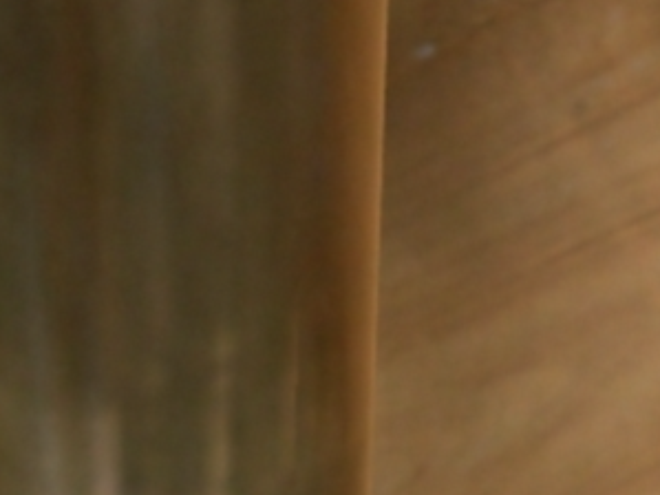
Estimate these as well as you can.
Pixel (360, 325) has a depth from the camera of 8 centimeters.
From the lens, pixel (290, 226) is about 7 centimeters away.
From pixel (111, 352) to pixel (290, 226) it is 1 centimeter.
